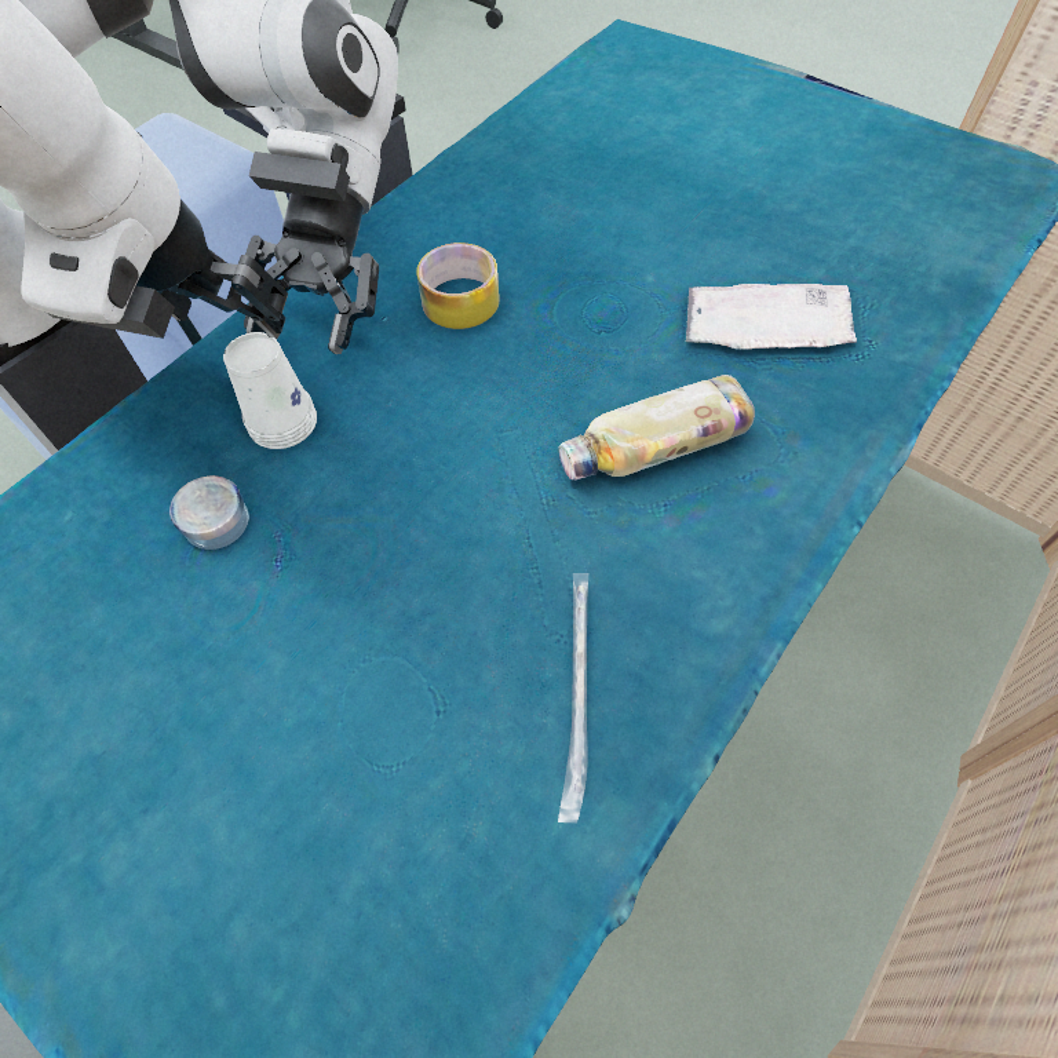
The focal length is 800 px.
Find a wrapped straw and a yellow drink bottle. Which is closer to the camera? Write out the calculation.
Wrapped straw: pixel (566, 803), depth: about 62.7 cm
Yellow drink bottle: pixel (657, 420), depth: about 75.8 cm
Comparison: 62.7 < 75.8
Closer to the camera: wrapped straw
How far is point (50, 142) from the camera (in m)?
0.448
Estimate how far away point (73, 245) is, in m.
0.520
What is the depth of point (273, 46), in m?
0.724
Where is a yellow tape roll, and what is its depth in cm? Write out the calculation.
Pixel: (482, 307)
Edges: (452, 243), (466, 327)
Apparent span = sqrt((466 - 452)^2 + (327 - 243)^2) = 85 px
Real span: about 10.1 cm
Depth = focal length * real span / apparent span = 800 * 10.1 / 85 = 95.1 cm
